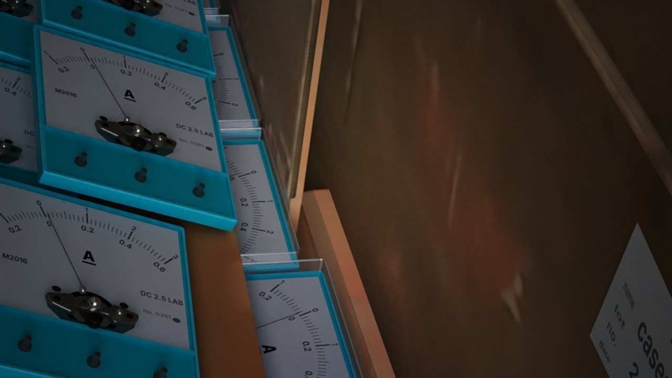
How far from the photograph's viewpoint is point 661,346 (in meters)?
0.486

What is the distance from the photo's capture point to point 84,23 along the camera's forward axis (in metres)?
0.838

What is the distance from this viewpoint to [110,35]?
84.1cm

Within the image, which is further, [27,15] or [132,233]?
[27,15]

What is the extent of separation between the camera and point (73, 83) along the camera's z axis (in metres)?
0.797

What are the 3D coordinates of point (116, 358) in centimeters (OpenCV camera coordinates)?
(-8.9, 6.9, 68.3)

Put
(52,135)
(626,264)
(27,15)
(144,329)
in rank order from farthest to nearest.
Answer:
(27,15) > (52,135) > (144,329) > (626,264)

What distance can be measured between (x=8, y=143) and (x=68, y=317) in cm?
12.1

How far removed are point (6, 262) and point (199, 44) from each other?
0.220m

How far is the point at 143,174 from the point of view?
0.763 m

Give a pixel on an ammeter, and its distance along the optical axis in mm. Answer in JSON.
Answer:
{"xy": [93, 121], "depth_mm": 781}

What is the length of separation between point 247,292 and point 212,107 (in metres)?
0.126

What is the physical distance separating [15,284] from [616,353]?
277 millimetres

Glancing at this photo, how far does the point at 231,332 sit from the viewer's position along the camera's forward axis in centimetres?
72.8

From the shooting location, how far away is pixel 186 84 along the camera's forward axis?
84.2 cm

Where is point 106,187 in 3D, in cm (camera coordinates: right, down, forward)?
(-10.2, -0.1, 74.7)

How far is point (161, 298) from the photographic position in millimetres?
723

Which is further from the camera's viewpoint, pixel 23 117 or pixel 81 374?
pixel 23 117
